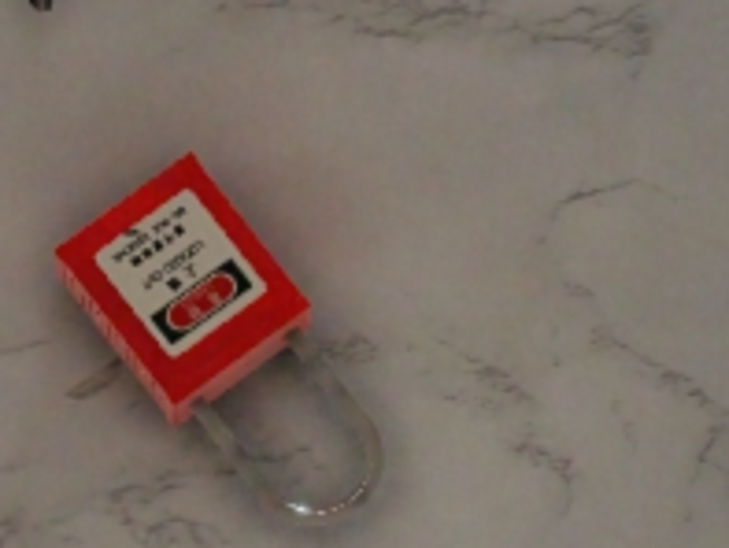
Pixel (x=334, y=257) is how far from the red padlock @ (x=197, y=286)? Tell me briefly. 0.04 m
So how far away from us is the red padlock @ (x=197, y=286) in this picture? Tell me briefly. Maybe 1.53 m.
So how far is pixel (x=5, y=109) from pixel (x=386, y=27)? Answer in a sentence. It's about 0.09 m.
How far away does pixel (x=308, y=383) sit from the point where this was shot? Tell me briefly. Roughly 1.55 m.
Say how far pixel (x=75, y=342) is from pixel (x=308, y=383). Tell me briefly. Just about 0.05 m.
